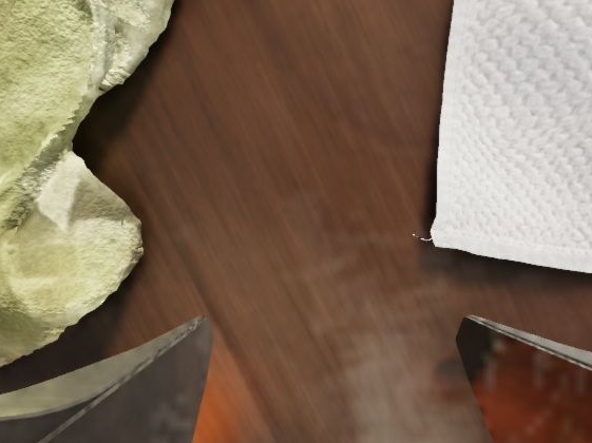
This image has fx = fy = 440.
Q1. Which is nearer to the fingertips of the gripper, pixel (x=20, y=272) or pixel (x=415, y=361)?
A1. Pixel (x=415, y=361) sits closer.

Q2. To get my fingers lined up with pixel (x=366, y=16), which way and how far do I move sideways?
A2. Just about 18 millimetres to the right.

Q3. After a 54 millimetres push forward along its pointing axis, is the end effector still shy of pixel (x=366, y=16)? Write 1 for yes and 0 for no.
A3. 1

